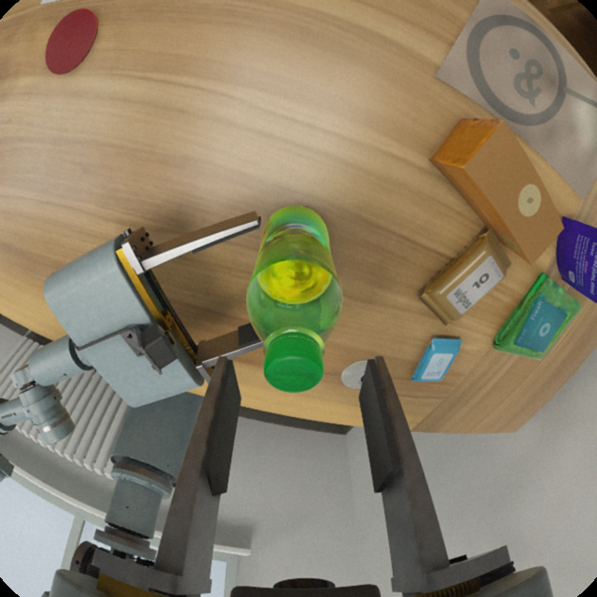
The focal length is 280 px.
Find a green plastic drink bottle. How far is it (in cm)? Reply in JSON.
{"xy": [289, 244], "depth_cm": 18.5}
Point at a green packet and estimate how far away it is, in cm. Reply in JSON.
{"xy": [509, 329], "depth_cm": 35.5}
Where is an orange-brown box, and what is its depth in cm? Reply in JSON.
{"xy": [467, 155], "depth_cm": 18.6}
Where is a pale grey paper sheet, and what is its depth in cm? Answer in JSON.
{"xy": [486, 67], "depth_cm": 18.1}
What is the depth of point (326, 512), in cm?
123.5
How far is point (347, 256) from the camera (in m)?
0.31
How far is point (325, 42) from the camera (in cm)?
18.7
